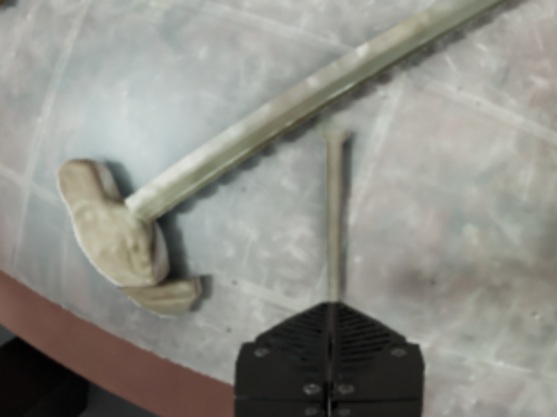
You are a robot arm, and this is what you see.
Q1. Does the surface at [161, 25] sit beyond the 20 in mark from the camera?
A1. No.

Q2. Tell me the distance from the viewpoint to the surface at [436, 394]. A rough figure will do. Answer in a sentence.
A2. From where the picture was taken, the surface at [436, 394] is about 10 in away.

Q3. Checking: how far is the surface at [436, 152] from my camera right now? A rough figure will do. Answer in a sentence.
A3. The surface at [436, 152] sits 9 in from the camera.

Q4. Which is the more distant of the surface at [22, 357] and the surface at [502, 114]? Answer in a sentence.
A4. Of the surface at [22, 357] and the surface at [502, 114], the more distant from the viewpoint is the surface at [22, 357].

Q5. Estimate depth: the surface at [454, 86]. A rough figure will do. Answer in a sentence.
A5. The surface at [454, 86] appears at a camera distance of 9 in.

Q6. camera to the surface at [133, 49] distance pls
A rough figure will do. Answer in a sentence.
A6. Measured from the camera, the surface at [133, 49] is 10 in away.

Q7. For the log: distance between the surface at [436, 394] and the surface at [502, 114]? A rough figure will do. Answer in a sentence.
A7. The direct distance between the surface at [436, 394] and the surface at [502, 114] works out to 7 in.

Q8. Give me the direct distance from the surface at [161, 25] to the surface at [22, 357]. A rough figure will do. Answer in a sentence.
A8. The actual distance between the surface at [161, 25] and the surface at [22, 357] is close to 29 in.

